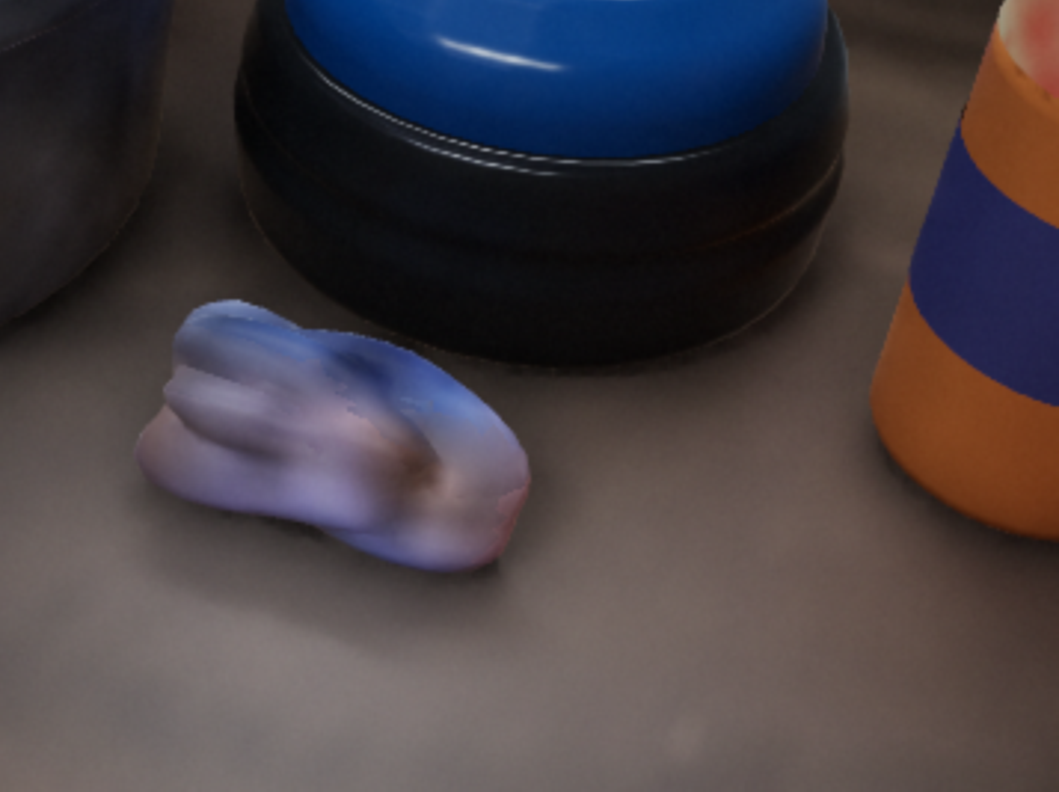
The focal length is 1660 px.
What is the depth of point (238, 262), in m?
0.238
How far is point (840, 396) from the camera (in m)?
0.221
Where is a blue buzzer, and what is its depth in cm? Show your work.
Location: (520, 188)
Edge pixels: (234, 91), (848, 91)
Size in the image = 848 - 234 = 614 px
Actual size ~ 8.2 cm
Distance from the camera = focal length * actual size / size in the image = 1660 * 8.2 / 614 = 22.2 cm
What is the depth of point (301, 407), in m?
0.188
